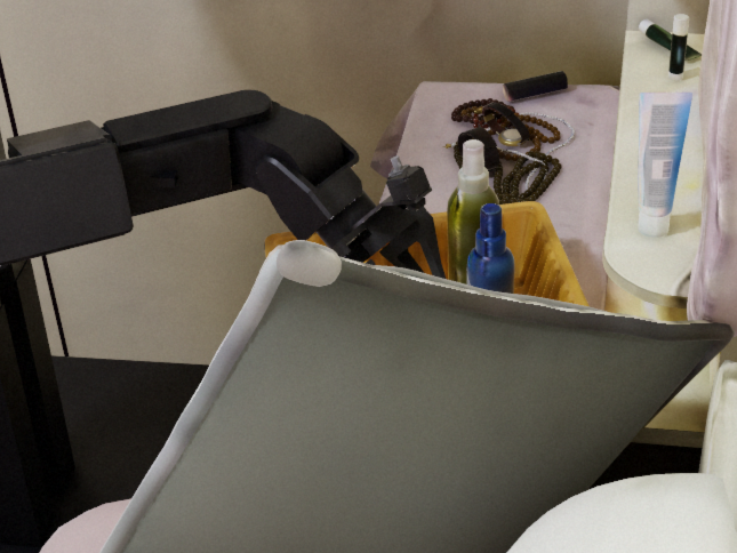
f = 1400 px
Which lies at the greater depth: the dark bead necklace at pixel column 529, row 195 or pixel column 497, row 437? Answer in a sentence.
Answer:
Comparing pixel column 497, row 437 and the dark bead necklace at pixel column 529, row 195, the more distant object is the dark bead necklace at pixel column 529, row 195.
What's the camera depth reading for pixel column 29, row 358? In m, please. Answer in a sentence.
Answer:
The camera's distance to pixel column 29, row 358 comes out to 1.71 metres.
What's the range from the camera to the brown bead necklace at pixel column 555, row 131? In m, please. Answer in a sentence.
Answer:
Measured from the camera, the brown bead necklace at pixel column 555, row 131 is 1.57 metres away.
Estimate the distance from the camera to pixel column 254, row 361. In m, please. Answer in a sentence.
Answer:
The estimated depth of pixel column 254, row 361 from the camera is 0.96 metres.
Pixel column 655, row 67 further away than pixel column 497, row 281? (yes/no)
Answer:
yes
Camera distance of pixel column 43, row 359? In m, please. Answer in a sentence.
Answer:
In this image, the depth of pixel column 43, row 359 is roughly 1.74 metres.
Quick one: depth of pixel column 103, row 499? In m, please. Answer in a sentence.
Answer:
In this image, the depth of pixel column 103, row 499 is roughly 1.84 metres.
